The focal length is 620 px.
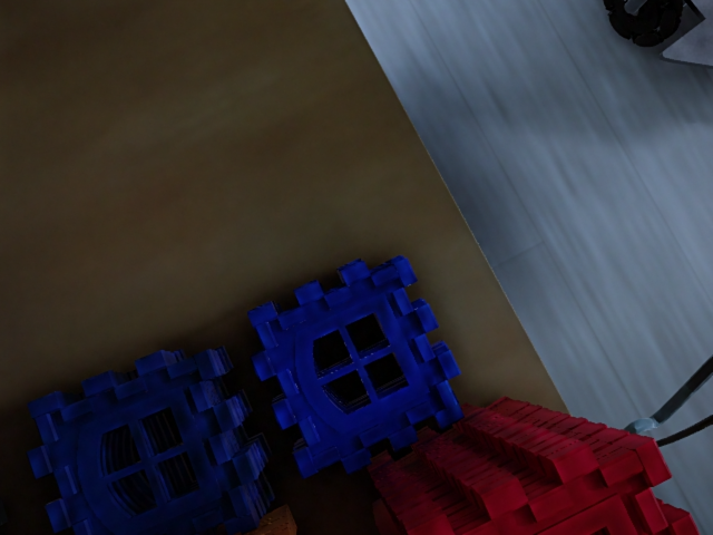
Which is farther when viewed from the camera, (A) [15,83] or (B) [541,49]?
(B) [541,49]

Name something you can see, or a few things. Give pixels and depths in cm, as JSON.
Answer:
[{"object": "long cable", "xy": [703, 378], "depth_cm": 27.4}]

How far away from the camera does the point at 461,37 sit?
1049 mm

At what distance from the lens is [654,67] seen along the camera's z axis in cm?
106.5

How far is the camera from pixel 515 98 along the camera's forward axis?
104.3 centimetres

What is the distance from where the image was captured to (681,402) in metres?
0.293

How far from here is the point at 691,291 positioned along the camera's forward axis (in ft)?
3.354

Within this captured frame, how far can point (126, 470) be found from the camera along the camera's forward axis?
164 millimetres

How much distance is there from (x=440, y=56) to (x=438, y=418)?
0.960 m

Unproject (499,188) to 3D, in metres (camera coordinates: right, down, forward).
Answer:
(0.234, -0.129, 1.022)

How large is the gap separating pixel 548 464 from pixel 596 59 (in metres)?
1.087

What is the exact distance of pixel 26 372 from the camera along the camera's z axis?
190 millimetres

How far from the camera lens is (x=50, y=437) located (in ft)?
0.532

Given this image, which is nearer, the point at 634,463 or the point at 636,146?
the point at 634,463

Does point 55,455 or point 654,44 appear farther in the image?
point 654,44

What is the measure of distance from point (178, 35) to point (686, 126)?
1063mm

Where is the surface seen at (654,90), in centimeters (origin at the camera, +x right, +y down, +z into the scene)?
(50.6, -30.0, 106.0)

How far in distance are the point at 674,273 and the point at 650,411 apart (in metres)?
0.228
